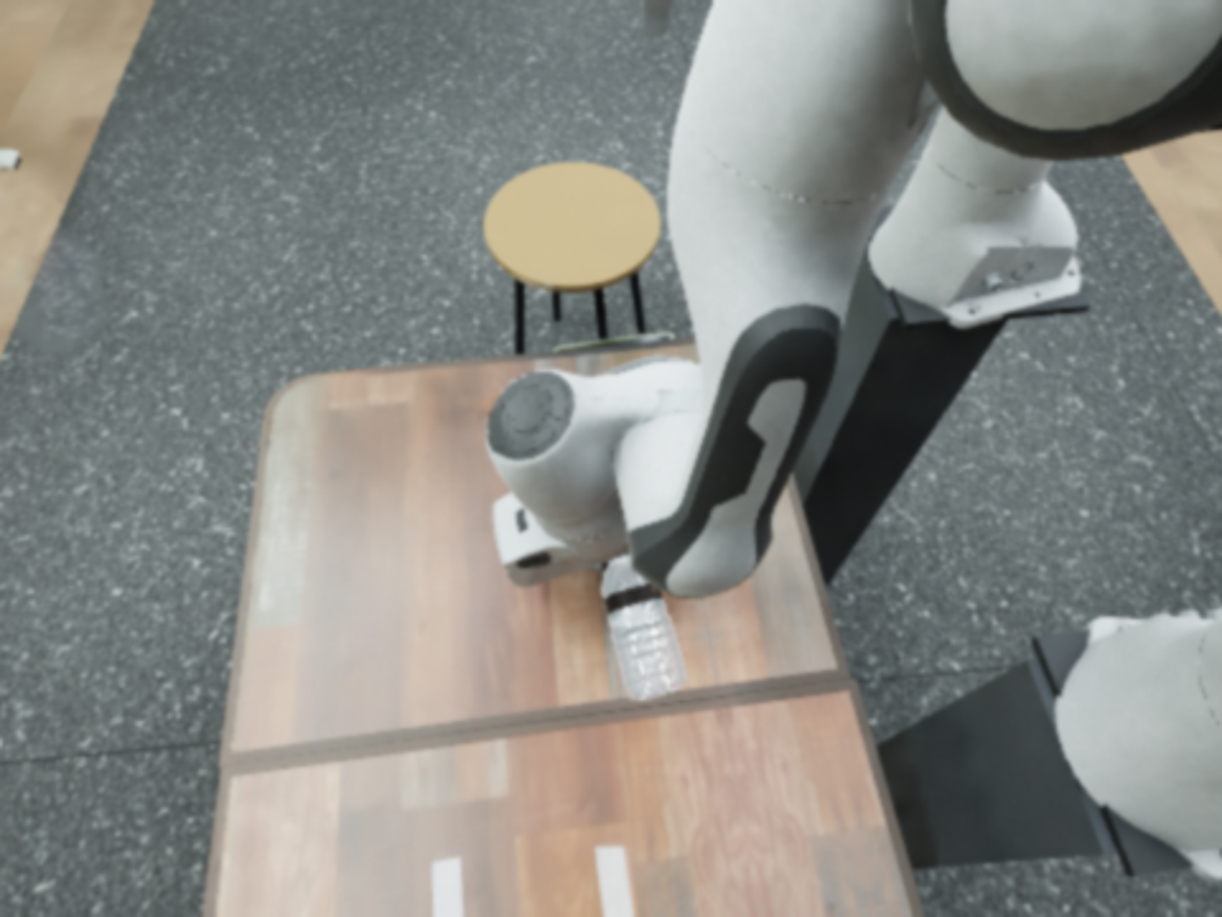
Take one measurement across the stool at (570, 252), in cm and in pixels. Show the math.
Real span ≈ 29.5 cm
Edges: (499, 264), (658, 239)
Span in the image = √((658 - 499)² + (264 - 239)²) = 161 px
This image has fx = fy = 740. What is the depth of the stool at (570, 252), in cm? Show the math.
Distance = focal length · real span / span in the image = 740 · 29.5 / 161 = 135.6 cm
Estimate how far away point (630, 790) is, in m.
0.675
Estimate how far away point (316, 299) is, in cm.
185.7
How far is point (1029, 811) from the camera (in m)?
0.618
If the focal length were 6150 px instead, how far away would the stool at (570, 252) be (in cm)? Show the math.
Distance = focal length · real span / span in the image = 6150 · 29.5 / 161 = 1126.9 cm
